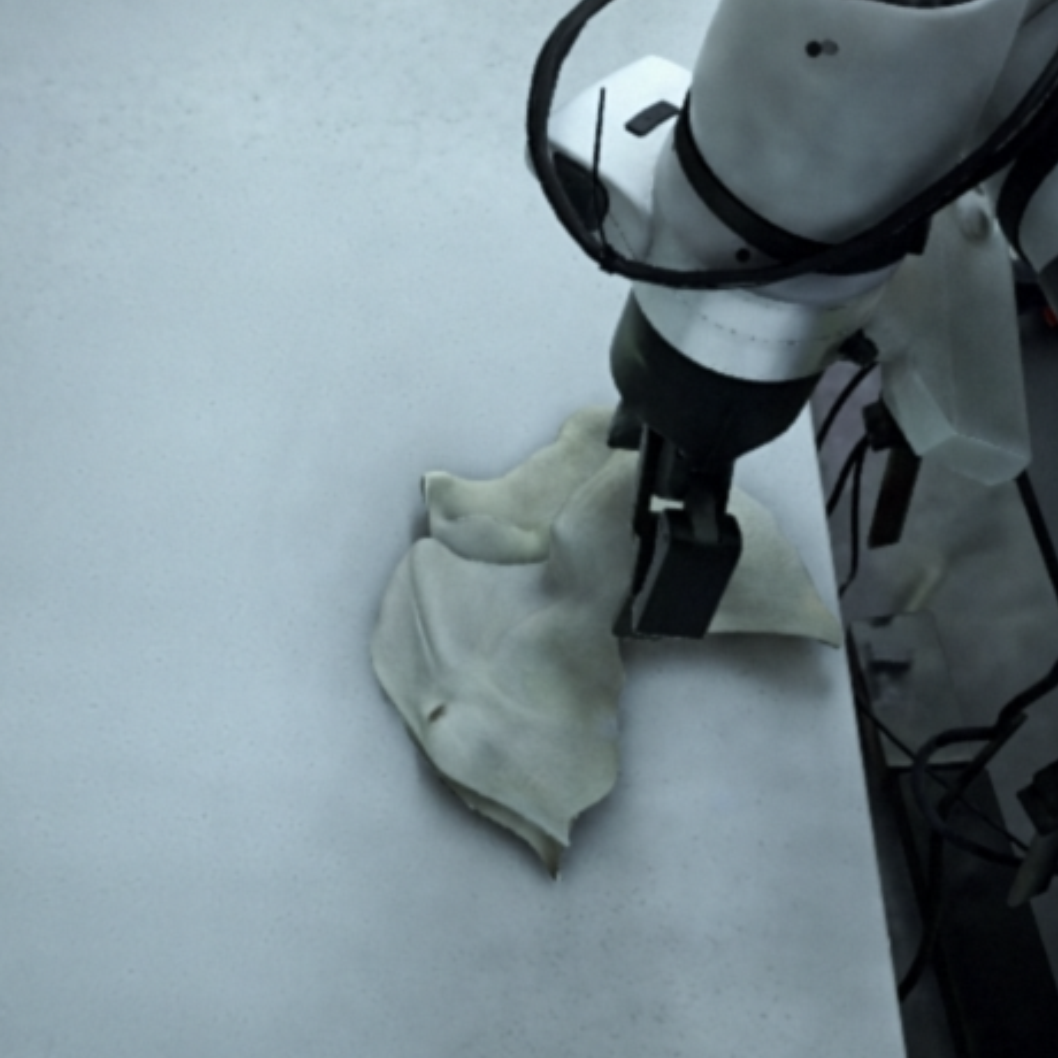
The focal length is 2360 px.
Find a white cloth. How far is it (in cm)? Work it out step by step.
Pixel: (449, 658)
Edge pixels: (373, 628), (618, 645)
Span in pixels = √((618 − 373)² + (645 − 628)²) = 246 px
Real span ≈ 10.9 cm
Distance = focal length × real span / span in pixels = 2360 × 10.9 / 246 = 104.6 cm
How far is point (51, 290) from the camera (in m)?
1.127
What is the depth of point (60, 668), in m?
1.033
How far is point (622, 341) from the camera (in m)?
0.841
